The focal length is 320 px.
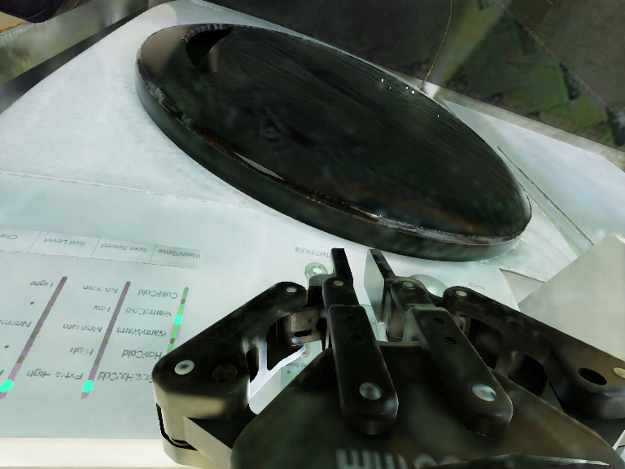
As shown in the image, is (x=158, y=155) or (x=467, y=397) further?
(x=158, y=155)

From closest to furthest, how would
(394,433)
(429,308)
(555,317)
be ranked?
(394,433), (429,308), (555,317)

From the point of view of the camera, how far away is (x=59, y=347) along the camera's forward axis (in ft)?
0.54

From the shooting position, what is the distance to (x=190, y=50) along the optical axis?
0.45 m

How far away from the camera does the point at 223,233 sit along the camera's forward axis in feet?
0.76

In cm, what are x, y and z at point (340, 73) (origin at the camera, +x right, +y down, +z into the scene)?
(4.2, -24.2, 48.5)

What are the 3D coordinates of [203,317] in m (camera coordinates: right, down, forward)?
(-0.065, 0.050, 0.192)

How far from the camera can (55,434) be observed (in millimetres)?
142

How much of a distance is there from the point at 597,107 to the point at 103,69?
4.883ft

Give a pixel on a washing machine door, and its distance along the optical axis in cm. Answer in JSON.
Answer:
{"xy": [364, 129], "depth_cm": 34.4}

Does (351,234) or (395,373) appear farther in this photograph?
(351,234)

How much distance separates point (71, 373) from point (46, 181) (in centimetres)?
13.8

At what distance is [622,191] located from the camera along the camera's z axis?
2.989 feet

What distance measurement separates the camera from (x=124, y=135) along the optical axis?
0.28 m

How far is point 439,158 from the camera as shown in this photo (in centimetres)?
36.7

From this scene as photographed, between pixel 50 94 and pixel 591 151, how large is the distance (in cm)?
166.2

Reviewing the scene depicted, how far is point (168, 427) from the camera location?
80 mm

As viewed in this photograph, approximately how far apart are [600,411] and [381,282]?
7.6cm
